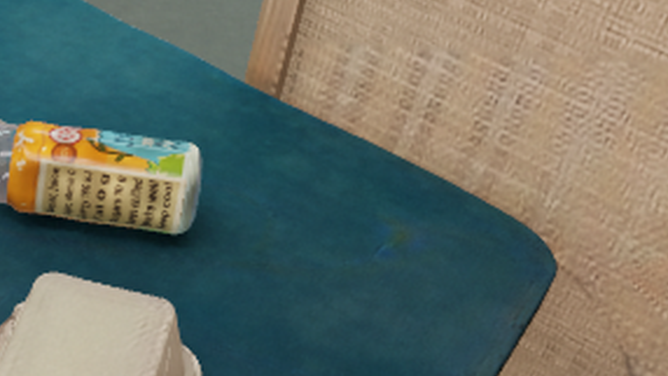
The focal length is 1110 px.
Prompt: Please tell me the depth of the orange juice bottle @ (40, 157) as seen from the camera.
Response: 27 in.

Prompt: How far apart, point to point, are pixel (108, 96) and pixel (293, 64)?
Response: 7 in.

Prompt: When you look at this picture and think about how far things are from the camera, which would you say is nearer, pixel (501, 258) or pixel (293, 64)?
Response: Pixel (501, 258).

Prompt: How far is it from the orange juice bottle @ (40, 157) over to pixel (66, 89)?
Response: 7 in.

Prompt: Camera distance of pixel (108, 96)?
Response: 33 in.

